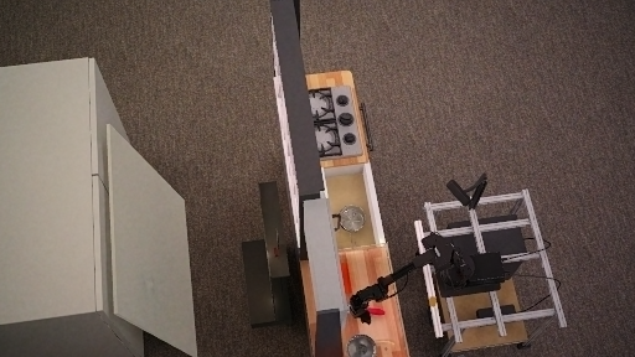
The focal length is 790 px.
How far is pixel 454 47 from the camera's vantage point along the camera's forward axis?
11.836 ft

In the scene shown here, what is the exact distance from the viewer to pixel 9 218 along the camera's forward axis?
2.442 meters

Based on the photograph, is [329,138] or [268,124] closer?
[329,138]

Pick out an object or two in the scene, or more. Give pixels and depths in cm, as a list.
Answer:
- silver pan (352, 216): 277.9 cm

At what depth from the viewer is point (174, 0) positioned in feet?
12.135

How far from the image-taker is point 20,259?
2385 millimetres

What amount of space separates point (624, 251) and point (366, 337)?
1306mm

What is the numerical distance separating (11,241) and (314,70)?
160.6 cm

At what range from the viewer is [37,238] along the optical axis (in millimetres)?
2415

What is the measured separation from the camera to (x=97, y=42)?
359.1 centimetres

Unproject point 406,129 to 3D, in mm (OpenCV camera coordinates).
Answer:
(382, -211, 3421)

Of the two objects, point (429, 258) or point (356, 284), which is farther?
point (356, 284)

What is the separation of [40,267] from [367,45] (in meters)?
1.842

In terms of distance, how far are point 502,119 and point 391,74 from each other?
0.527 metres

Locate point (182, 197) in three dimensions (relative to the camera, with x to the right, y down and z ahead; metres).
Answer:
(-0.554, 0.079, 3.267)

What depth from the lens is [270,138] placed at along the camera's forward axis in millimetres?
3393

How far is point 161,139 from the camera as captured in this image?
133.17 inches

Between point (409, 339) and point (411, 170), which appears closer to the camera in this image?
point (409, 339)
